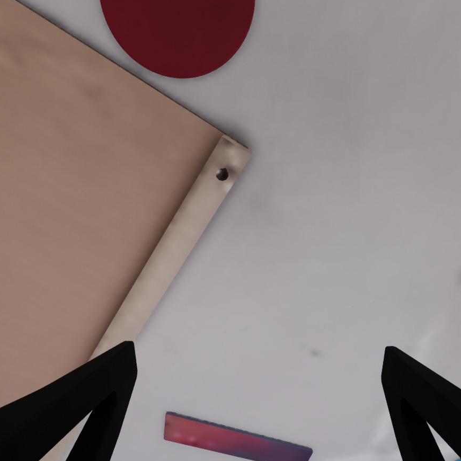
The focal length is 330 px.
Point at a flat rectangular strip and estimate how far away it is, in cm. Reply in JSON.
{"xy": [207, 436], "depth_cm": 28.5}
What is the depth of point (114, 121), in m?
0.20
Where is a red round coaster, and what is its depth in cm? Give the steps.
Pixel: (176, 8)
Edges: (101, 6), (254, 6)
Size in the image = 254 - 101 = 153 px
Physical size ≈ 8.9 cm
Distance = focal length * physical size / size in the image = 330 * 8.9 / 153 = 19.2 cm
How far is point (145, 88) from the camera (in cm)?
19.8
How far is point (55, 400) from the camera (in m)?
0.07
